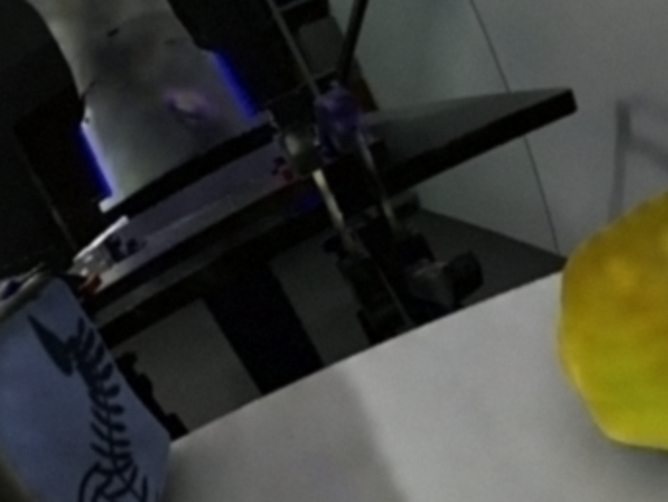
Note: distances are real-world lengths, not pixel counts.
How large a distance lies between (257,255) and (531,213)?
1613mm

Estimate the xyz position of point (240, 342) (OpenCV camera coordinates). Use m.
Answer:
(-0.076, 0.074, 0.389)

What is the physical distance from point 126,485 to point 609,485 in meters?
0.13

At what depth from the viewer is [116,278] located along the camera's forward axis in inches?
12.36

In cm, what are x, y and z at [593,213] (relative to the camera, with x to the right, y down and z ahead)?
(78.0, -13.7, 134.6)

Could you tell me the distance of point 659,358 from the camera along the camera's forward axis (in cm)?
6.0

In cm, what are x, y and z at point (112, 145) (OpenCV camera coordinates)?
(-19.2, -9.8, 39.7)

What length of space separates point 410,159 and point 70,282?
0.23 m

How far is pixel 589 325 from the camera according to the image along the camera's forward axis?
0.230 feet

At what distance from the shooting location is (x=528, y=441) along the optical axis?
0.10 m

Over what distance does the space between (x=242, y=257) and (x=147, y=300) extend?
0.06m

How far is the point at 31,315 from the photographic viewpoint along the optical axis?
117 millimetres

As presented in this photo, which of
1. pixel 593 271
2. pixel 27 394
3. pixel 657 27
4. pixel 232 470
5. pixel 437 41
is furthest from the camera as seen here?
pixel 437 41

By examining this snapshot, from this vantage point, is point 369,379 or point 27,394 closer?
point 27,394

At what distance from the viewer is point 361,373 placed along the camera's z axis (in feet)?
0.53

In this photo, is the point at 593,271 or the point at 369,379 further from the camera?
the point at 369,379

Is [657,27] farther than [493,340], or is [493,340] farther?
[657,27]

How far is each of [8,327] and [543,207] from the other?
1.72 m

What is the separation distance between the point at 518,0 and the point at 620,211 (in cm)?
64.5

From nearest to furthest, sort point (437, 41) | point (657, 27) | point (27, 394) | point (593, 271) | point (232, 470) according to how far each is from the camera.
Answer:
point (593, 271), point (27, 394), point (232, 470), point (657, 27), point (437, 41)

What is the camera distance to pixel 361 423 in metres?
0.14

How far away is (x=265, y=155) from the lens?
0.47 m

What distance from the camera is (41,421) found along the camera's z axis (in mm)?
105
